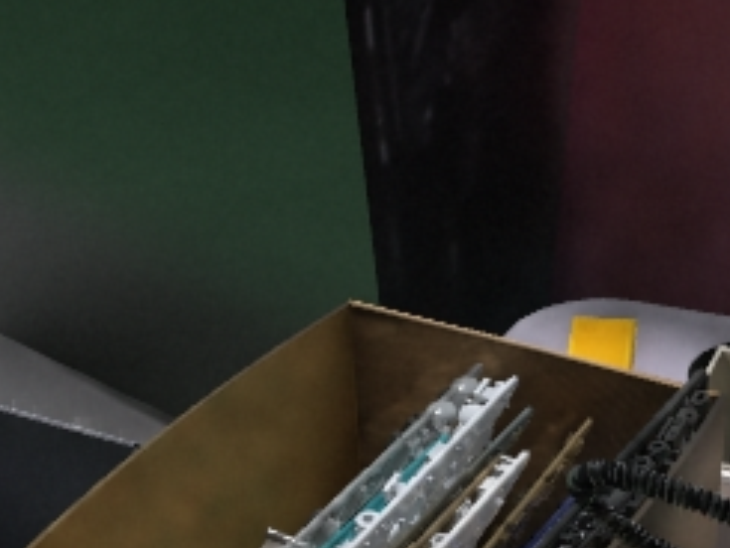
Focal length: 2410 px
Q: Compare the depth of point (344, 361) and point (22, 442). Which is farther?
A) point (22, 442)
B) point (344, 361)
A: A) point (22, 442)
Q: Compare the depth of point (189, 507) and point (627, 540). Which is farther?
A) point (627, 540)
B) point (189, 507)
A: B) point (189, 507)
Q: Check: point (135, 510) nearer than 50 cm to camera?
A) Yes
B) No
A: B) No
